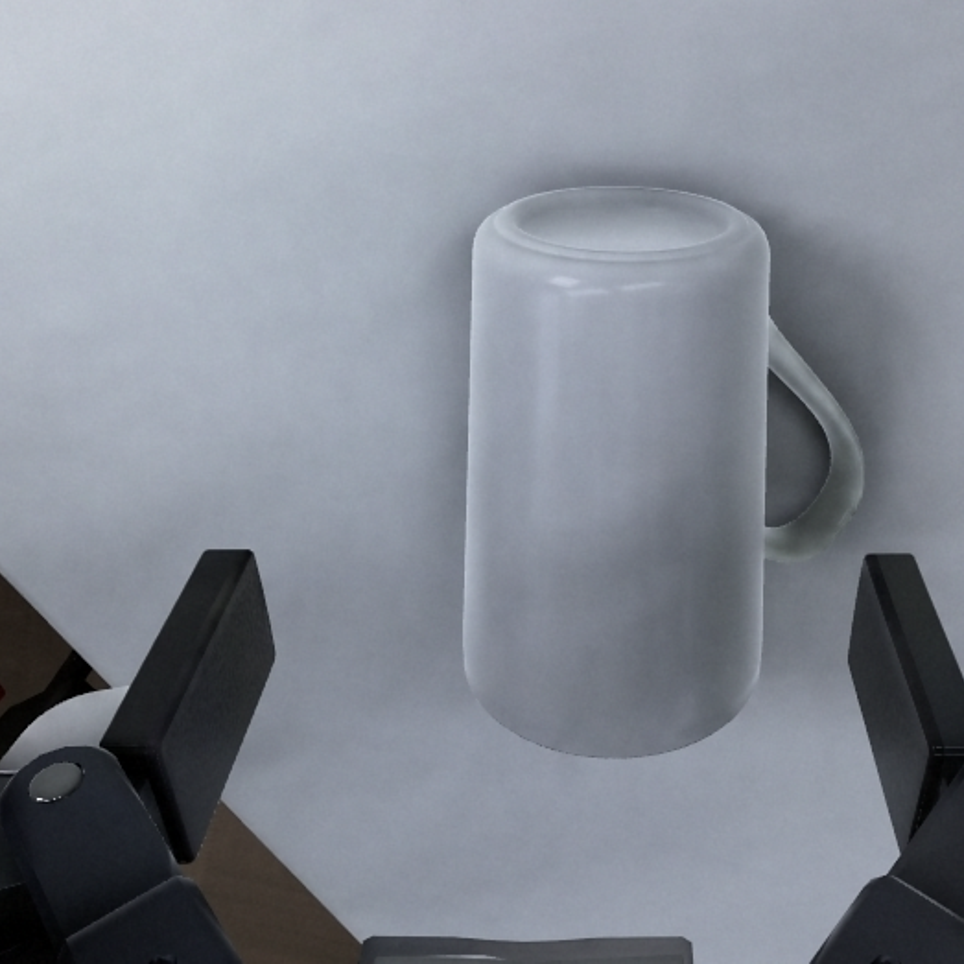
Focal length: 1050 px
<question>how much left or right till im lined up with the white mug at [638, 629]
In m, please.</question>
<answer>0.014 m to the right</answer>
<question>From the jaws, how far left or right is pixel [837, 478]? In m, please.</question>
<answer>0.076 m to the right</answer>
<question>Please estimate how far the white mug lies ahead of the gripper tips along its pointing axis. In m, please.</question>
<answer>0.057 m</answer>
<question>In the left-right direction, how far is pixel [493, 87] from the fingers? In m, please.</question>
<answer>0.022 m to the left</answer>
<question>how far till the fingertips are even with pixel [441, 415]
In m, please.</question>
<answer>0.138 m</answer>
